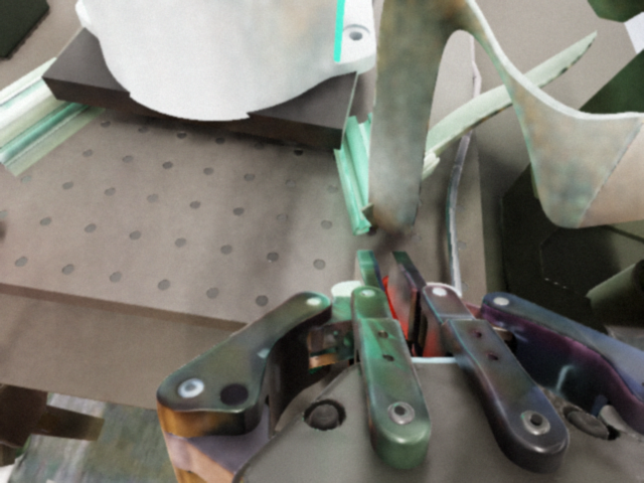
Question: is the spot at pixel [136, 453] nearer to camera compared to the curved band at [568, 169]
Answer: no

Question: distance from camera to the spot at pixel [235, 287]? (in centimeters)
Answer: approx. 19.8 cm

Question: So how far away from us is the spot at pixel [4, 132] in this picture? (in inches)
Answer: approx. 8.5 in

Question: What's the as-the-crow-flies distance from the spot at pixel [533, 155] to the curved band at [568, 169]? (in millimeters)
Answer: approx. 11 mm

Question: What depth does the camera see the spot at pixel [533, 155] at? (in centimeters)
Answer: approx. 9.9 cm

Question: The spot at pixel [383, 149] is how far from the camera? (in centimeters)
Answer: approx. 13.8 cm

